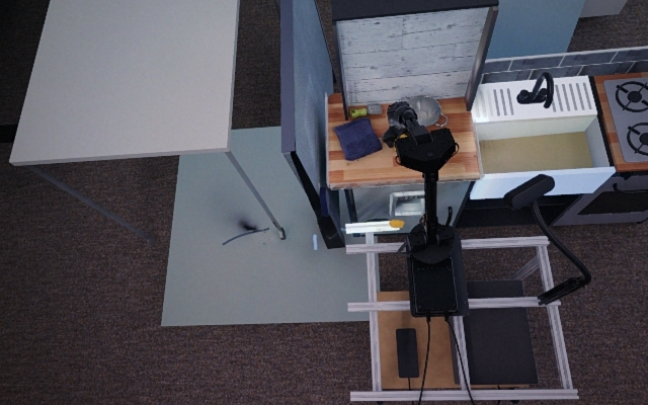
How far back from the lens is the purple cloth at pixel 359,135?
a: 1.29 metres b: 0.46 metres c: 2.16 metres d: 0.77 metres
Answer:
a: 1.29 metres
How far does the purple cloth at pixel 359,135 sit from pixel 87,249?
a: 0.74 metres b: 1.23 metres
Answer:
b: 1.23 metres
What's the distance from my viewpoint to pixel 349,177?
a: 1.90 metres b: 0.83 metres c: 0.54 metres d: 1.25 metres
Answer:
d: 1.25 metres
